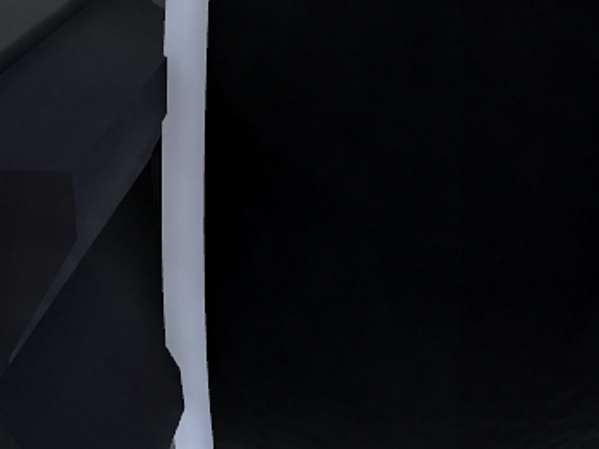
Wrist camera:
[request] Need depth of the spot at (351, 43) from the camera. (in metres) Tell me briefly.
[reply] The camera is separated from the spot at (351, 43) by 0.073 m.
[request] Need depth of the spot at (183, 42) from the camera. (in metres) Tell me briefly.
[reply] The camera is separated from the spot at (183, 42) by 0.075 m.
[request] Need depth of the spot at (315, 425) from the camera. (in metres) Tell me briefly.
[reply] The camera is separated from the spot at (315, 425) by 0.081 m.
[request] Need depth of the spot at (308, 184) from the camera. (in metres) Tell me briefly.
[reply] The camera is separated from the spot at (308, 184) by 0.074 m.
[request] Need depth of the spot at (372, 319) from the camera. (in metres) Tell me briefly.
[reply] The camera is separated from the spot at (372, 319) by 0.076 m.
[request] Need depth of the spot at (422, 35) from the camera. (in metres) Tell me briefly.
[reply] The camera is separated from the spot at (422, 35) by 0.073 m.
[request] Distance of the spot at (212, 277) from the lens? (in metres) Tell me briefly.
[reply] The spot at (212, 277) is at a depth of 0.078 m.
